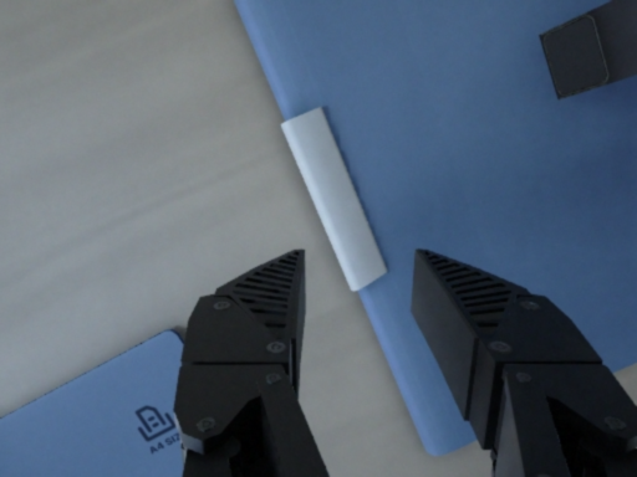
What's the z-distance of point (474, 375) from the camera? About 10.4 cm.
Point (307, 331) closer than 16 cm to the lens? Nope.
Identify whichever of point (154, 321) and point (283, 283) lies farther from the camera. Point (154, 321).
Find which of point (597, 92) and point (566, 336) lies farther from the camera. Point (597, 92).
is the camera less than 8.5 cm away from point (599, 99) Nope.
how far is it point (474, 375) to point (566, 336) About 2.4 cm.
